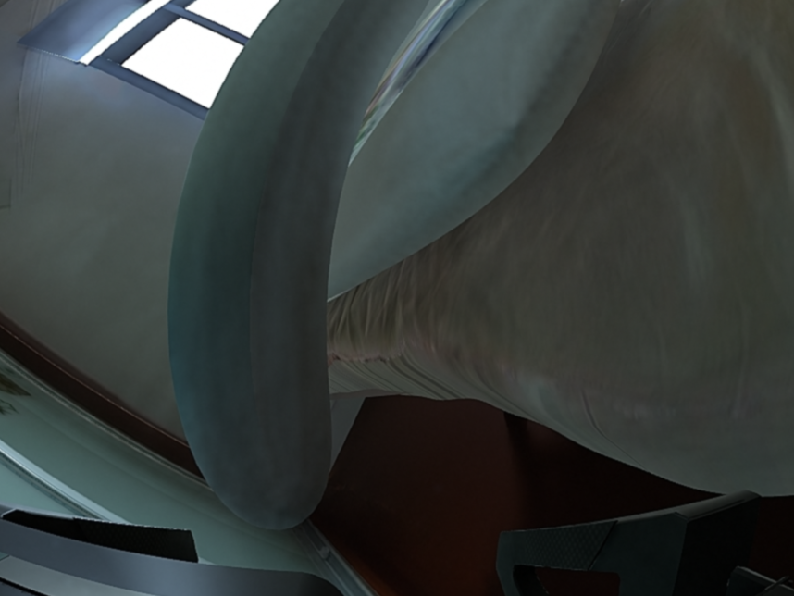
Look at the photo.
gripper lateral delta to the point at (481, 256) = 5.7 centimetres right
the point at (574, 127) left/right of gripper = right
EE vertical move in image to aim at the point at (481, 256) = up
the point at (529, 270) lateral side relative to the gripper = right
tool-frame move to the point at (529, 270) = 6.7 centimetres right, then 9.3 centimetres up, then 2.2 centimetres forward
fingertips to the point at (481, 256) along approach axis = 4.9 centimetres
